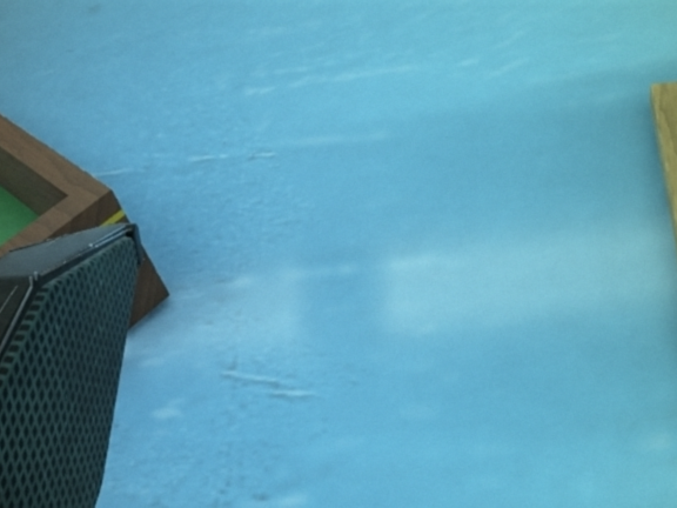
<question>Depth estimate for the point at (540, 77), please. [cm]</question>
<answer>About 28.1 centimeters from the camera.</answer>
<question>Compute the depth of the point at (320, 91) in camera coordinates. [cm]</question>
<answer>30.1 centimeters from the camera.</answer>
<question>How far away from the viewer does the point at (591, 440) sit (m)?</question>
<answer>Roughly 0.192 meters.</answer>
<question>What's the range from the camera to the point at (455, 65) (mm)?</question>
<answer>Roughly 295 millimeters.</answer>
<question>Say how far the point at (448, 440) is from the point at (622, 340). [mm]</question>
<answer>Approximately 49 millimeters.</answer>
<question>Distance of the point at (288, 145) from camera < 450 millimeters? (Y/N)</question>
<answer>Y</answer>
